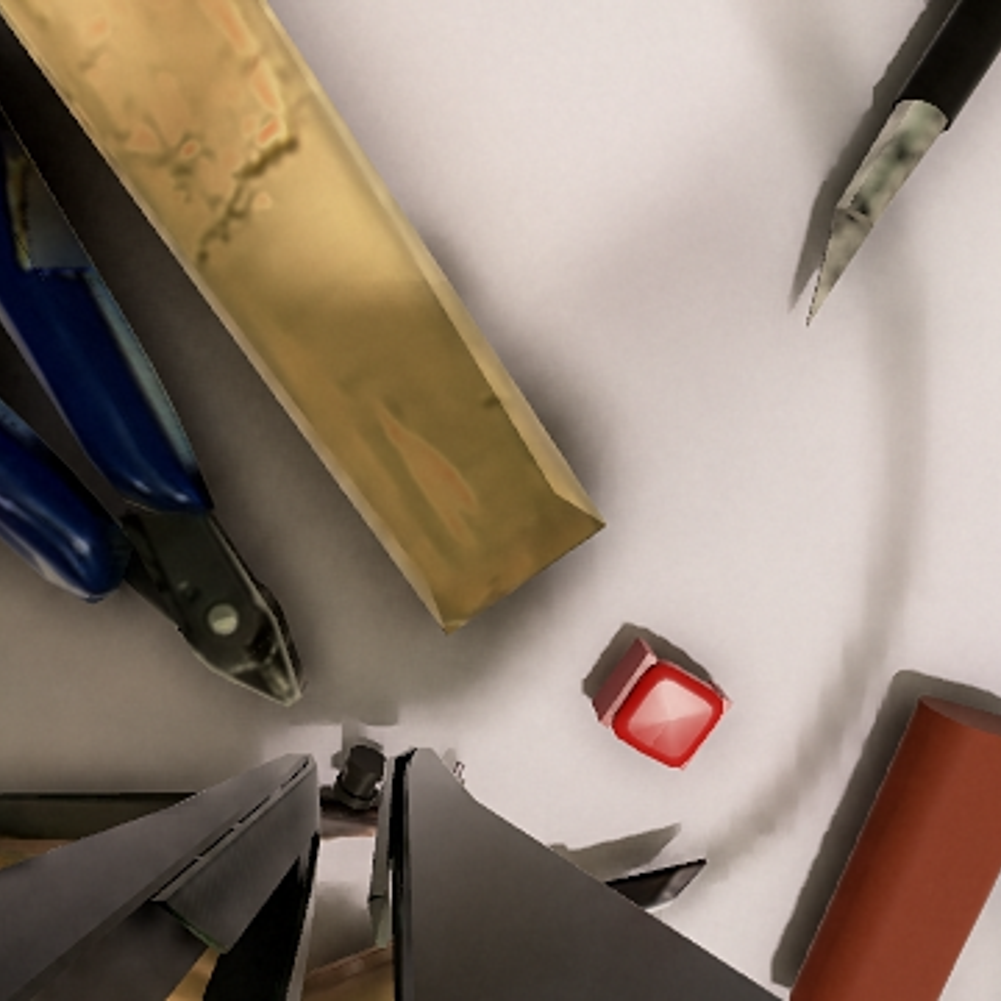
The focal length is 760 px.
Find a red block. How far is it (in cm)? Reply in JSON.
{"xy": [663, 693], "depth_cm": 12.0}
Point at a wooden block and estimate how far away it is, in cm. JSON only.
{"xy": [490, 474], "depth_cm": 9.7}
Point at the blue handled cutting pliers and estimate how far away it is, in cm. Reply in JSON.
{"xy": [204, 568], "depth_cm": 12.0}
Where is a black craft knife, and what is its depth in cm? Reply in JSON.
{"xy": [913, 134], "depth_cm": 10.5}
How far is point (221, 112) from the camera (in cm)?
8.8
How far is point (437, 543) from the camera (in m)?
0.098
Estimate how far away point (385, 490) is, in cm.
9.7
